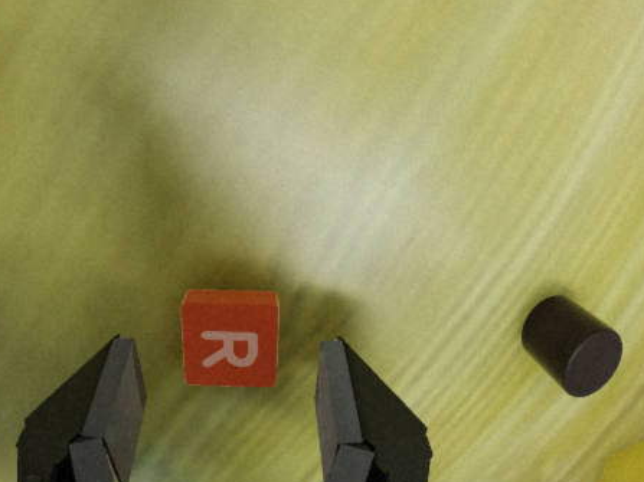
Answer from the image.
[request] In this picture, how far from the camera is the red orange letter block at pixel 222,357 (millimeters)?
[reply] 149 millimeters
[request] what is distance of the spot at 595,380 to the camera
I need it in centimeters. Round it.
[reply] 15 centimeters
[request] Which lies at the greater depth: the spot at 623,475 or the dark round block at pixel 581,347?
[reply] the spot at 623,475
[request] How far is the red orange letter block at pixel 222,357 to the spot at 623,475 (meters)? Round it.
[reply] 0.22 meters
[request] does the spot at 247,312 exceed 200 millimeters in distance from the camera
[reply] nope
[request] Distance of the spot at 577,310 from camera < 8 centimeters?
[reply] nope
